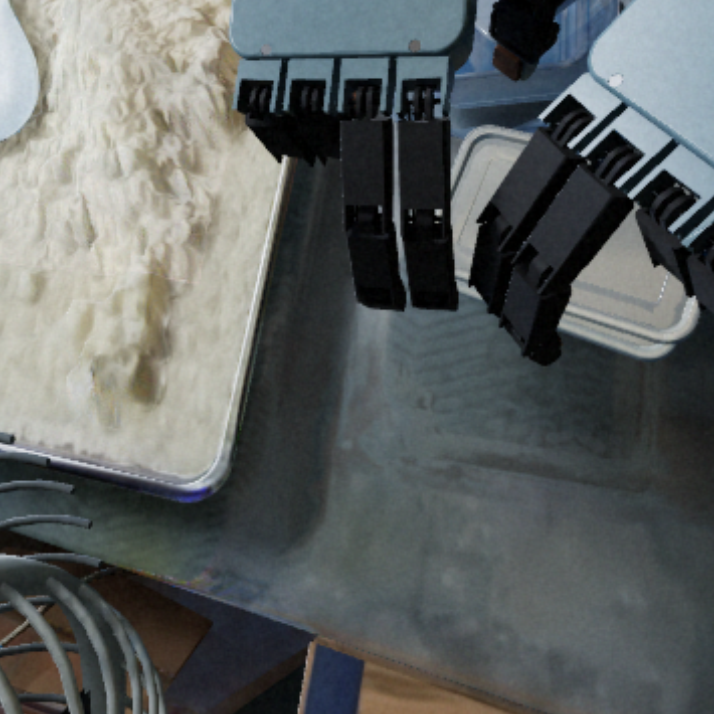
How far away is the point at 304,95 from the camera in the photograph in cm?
28.3

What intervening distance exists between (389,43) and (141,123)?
261 millimetres

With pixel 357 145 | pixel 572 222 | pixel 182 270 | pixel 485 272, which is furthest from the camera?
pixel 182 270

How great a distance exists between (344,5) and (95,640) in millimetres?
252

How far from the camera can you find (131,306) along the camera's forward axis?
44.9 cm

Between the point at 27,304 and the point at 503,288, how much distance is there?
364 mm

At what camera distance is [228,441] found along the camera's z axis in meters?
0.422

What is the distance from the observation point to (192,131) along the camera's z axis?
469mm

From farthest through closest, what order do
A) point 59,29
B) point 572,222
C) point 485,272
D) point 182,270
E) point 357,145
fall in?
point 59,29
point 182,270
point 485,272
point 357,145
point 572,222

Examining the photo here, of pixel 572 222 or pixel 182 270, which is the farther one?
pixel 182 270

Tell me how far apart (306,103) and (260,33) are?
0.039 metres

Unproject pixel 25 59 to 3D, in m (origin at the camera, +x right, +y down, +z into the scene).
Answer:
(-0.285, -0.256, 0.520)

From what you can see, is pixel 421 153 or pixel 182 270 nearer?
pixel 421 153

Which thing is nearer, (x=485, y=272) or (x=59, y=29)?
(x=485, y=272)

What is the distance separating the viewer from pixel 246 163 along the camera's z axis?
46.8cm

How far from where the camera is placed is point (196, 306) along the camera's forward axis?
0.455m

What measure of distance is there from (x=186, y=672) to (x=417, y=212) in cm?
53.3

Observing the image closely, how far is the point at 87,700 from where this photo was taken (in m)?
0.239

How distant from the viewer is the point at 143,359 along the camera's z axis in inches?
17.46

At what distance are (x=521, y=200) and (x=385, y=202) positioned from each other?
0.190 feet

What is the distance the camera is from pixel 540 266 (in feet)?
0.922

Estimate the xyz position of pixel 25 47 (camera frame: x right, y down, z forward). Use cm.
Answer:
(-28.5, -26.6, 51.9)

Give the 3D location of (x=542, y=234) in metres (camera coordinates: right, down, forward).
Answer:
(0.074, -0.051, 0.274)
